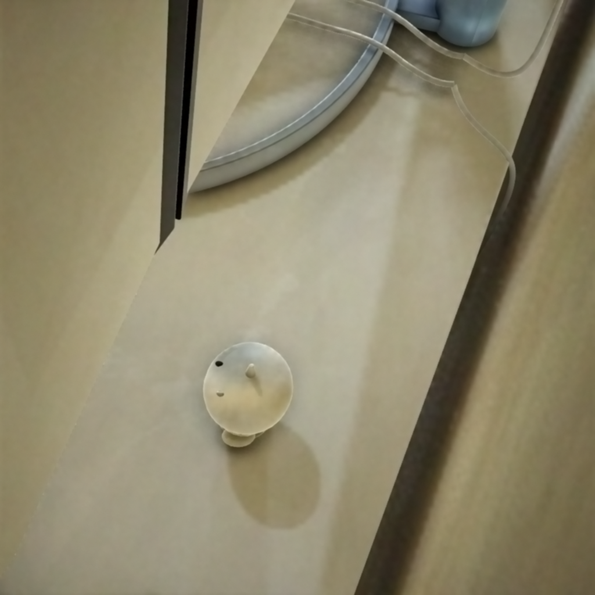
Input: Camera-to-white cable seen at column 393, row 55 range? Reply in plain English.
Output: Along the camera's viewing axis, the white cable seen at column 393, row 55 is 68.5 centimeters out.
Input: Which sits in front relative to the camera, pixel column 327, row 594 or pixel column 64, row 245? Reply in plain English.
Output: Of pixel column 327, row 594 and pixel column 64, row 245, the shallower in depth is pixel column 64, row 245.
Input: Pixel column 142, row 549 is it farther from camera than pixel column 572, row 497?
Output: yep
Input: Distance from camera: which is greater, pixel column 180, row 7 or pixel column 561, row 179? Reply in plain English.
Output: Between pixel column 180, row 7 and pixel column 561, row 179, the more distant from the lens is pixel column 561, row 179.
